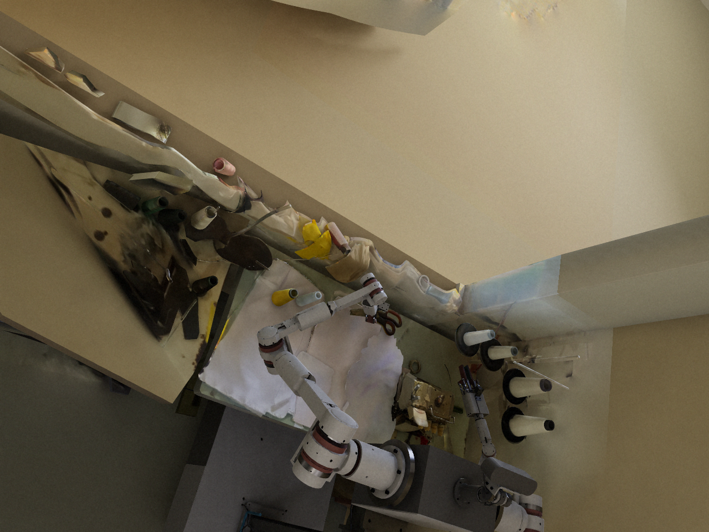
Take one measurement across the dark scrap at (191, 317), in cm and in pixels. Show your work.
Physical size ≈ 15.8 cm
Endpoints: (184, 289), (197, 339)
Size in the image = √((197 - 184)² + (339 - 289)²) = 52 px
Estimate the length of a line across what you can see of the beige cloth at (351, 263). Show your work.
Physical size ≈ 15.9 cm
Endpoints: (334, 278), (368, 250)
Size in the image = √((368 - 334)² + (278 - 250)²) = 44 px
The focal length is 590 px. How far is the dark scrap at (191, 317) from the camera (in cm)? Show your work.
Distance = focal length · physical size / size in the image = 590 · 15.8 / 52 = 179.3 cm
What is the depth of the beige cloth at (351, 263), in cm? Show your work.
Distance = focal length · physical size / size in the image = 590 · 15.9 / 44 = 213.2 cm
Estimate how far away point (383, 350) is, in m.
2.117
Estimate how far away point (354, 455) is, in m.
1.403
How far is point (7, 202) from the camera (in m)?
1.603
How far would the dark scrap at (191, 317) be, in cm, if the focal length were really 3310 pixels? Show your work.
Distance = focal length · physical size / size in the image = 3310 · 15.8 / 52 = 1005.7 cm
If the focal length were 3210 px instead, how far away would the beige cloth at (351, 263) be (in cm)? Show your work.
Distance = focal length · physical size / size in the image = 3210 · 15.9 / 44 = 1160.0 cm
